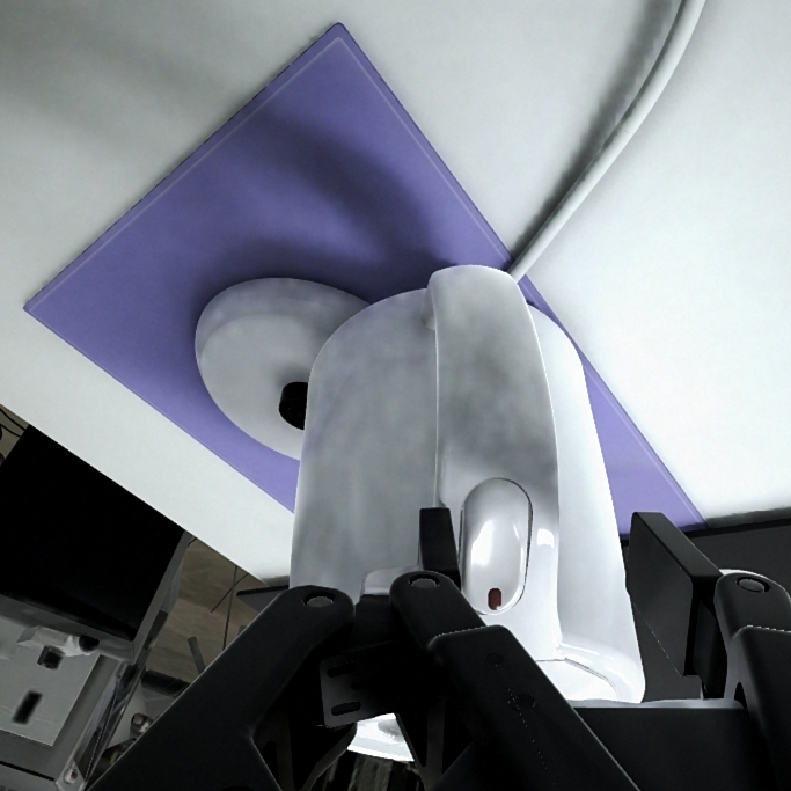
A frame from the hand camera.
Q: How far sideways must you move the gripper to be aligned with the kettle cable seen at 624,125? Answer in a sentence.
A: My estimate is 3.9 cm right.
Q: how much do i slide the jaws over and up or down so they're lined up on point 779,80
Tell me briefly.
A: 8.5 cm right and 12.1 cm up, then it's aligned.
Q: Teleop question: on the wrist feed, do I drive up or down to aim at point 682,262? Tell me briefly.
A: Up in the wrist-cam view.
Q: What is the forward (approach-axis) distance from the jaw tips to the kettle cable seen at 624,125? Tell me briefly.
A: Approx. 8.7 cm.
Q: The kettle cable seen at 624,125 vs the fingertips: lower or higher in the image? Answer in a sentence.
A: The kettle cable seen at 624,125 is higher in the image.
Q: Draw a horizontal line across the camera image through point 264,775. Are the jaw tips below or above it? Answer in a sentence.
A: The jaw tips appear above point 264,775 in the camera image.
